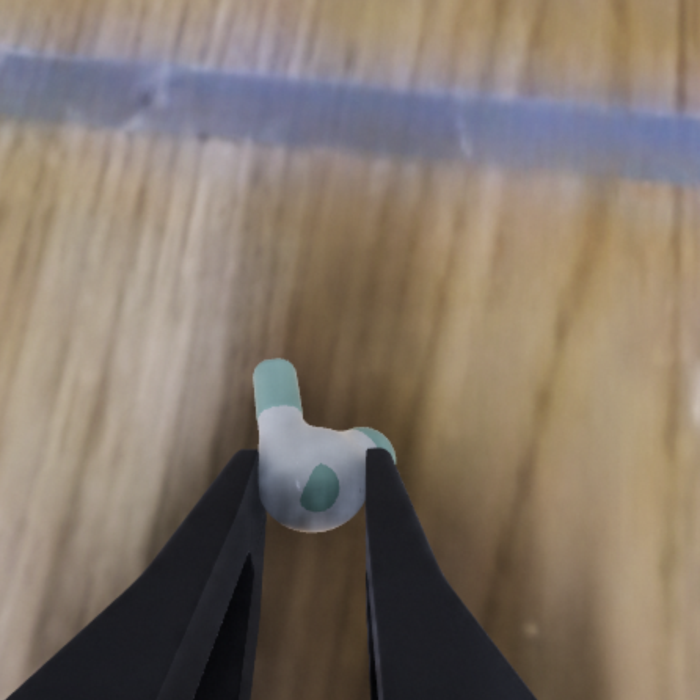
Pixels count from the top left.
(1) Distance of the surface at (457, 379) from the lens, in cm? Round it. Digits only.
Solution: 16
(2) Tell me the distance between the camera and the surface at (283, 601). Measure in cm. Round it. Digits only.
Solution: 15
(3) what depth is the surface at (27, 245) at
Measure in cm. Round it. Digits only.
Solution: 18
